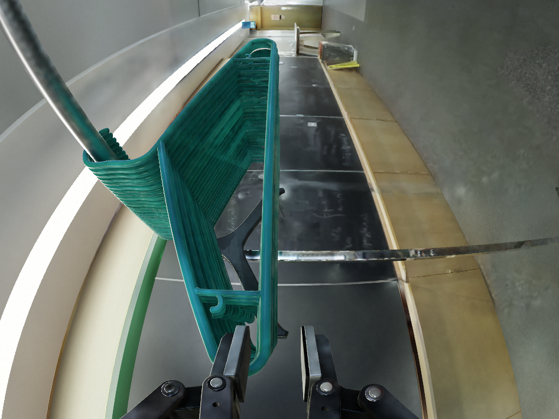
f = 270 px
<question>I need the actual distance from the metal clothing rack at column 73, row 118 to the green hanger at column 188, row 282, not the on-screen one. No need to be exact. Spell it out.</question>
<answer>Twenty centimetres</answer>
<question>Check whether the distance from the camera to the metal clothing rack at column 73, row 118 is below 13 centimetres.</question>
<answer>No</answer>
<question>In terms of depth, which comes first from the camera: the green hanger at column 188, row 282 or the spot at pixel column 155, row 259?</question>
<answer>The green hanger at column 188, row 282</answer>
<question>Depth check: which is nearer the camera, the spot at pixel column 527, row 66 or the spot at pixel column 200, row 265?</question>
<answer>The spot at pixel column 200, row 265</answer>
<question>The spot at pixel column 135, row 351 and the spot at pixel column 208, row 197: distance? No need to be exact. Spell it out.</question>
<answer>One hundred thirty-one centimetres</answer>
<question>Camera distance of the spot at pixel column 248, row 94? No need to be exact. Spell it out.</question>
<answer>Thirty-eight centimetres</answer>
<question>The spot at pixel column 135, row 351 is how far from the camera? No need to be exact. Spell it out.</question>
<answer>One hundred eighteen centimetres</answer>
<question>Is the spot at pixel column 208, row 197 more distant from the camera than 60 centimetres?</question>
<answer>No</answer>
